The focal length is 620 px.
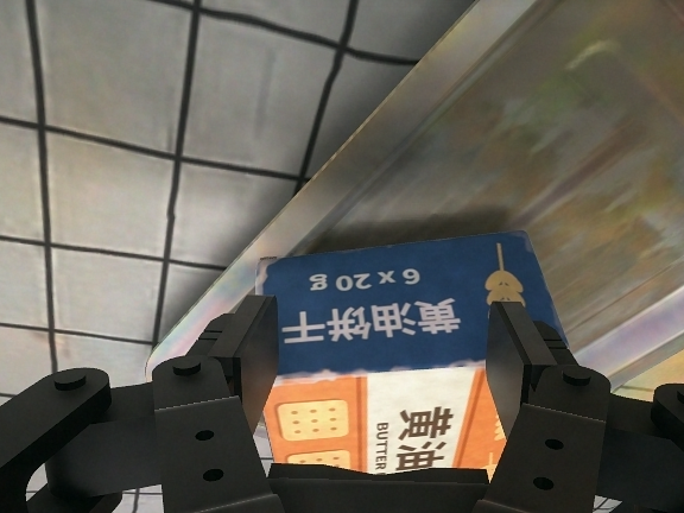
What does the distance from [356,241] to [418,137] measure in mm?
48

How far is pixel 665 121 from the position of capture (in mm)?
188

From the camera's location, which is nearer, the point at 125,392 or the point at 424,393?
the point at 125,392

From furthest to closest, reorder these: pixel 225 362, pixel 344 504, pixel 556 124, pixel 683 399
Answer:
pixel 556 124 > pixel 225 362 > pixel 683 399 > pixel 344 504

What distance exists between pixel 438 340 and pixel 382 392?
0.022 m

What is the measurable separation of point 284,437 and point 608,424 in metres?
0.112

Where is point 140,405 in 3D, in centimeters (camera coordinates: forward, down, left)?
(11.2, 2.6, 3.5)

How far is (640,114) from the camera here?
186 millimetres

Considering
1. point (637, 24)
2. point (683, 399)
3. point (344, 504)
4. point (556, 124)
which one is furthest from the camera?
point (556, 124)

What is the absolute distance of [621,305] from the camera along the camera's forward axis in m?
0.255

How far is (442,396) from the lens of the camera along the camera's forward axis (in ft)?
0.593

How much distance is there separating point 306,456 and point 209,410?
4.67 inches

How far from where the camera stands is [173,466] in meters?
0.079

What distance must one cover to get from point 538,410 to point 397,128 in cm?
9.9

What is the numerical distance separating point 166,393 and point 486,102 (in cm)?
12.4

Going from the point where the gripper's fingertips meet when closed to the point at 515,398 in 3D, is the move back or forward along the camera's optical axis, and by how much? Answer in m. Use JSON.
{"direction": "back", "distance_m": 0.031}

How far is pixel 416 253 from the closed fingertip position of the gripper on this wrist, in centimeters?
5.0

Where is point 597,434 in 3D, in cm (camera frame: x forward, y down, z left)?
(8.4, 2.5, -3.6)

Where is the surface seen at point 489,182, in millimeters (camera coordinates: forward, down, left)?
(202, -25, -49)

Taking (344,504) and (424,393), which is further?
(424,393)

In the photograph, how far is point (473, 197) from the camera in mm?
207

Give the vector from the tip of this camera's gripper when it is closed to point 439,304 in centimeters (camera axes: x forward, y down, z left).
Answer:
(3.0, -0.6, -1.9)

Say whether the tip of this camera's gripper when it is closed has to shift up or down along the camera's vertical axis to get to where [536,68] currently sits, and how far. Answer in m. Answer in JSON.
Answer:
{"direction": "up", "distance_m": 0.074}

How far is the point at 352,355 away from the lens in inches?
6.87

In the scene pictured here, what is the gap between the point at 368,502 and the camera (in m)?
0.080

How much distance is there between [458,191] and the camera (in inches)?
8.04

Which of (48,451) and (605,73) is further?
(605,73)
